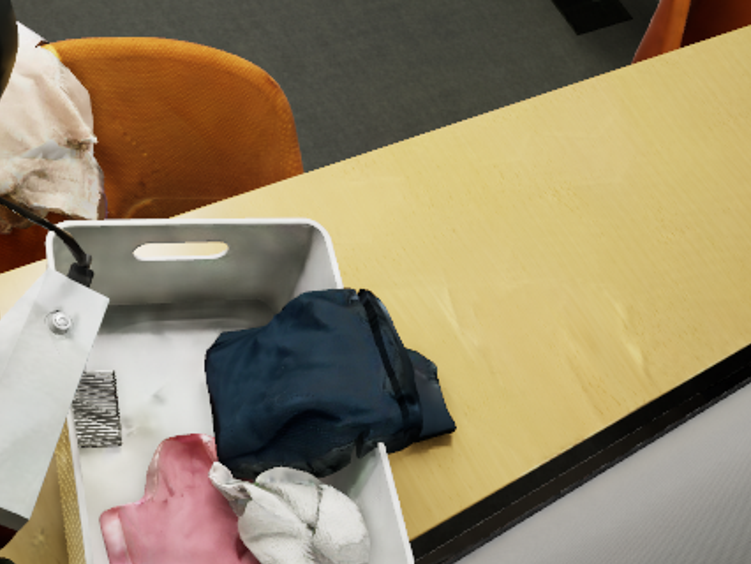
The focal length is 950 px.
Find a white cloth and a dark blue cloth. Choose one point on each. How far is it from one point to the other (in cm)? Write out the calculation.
White cloth: pixel (298, 554), depth ≈ 89.8 cm
Dark blue cloth: pixel (374, 390), depth ≈ 88.8 cm
Gap in the image plane ≈ 17.1 cm
Depth gap = 89.8 - 88.8 = 1.0 cm
Straight-line distance = √(gap in the image plane² + depth gap²) = √(17.1² + 1.0²) = 17.1 cm
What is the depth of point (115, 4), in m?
2.219
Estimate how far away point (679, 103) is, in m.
1.472
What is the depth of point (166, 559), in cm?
91.8
